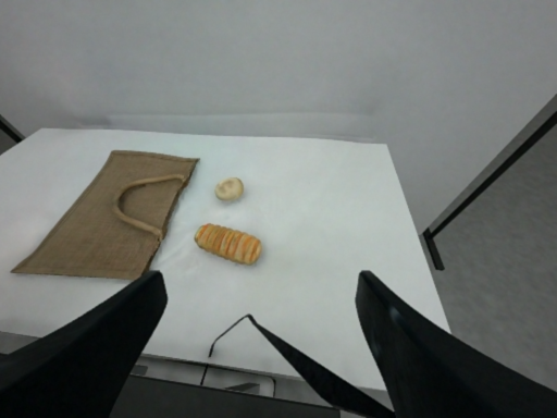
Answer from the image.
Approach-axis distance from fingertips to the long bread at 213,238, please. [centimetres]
29.3 cm
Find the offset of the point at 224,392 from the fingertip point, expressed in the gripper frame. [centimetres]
5.6 cm to the left / 22.4 cm down / 6.4 cm forward
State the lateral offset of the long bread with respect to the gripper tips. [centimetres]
12.6 cm to the left
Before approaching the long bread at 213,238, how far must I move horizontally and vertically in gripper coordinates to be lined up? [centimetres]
12.6 cm to the left / 14.2 cm down
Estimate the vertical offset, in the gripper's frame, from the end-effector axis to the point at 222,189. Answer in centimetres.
7.4 cm down
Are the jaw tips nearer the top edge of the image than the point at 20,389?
yes
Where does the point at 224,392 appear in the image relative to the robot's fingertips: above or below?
below
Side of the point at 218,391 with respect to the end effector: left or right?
left
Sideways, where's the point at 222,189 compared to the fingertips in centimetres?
13.2 cm to the left
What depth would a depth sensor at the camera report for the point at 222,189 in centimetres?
52.6 cm
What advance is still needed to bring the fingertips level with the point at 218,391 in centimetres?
6.5 cm
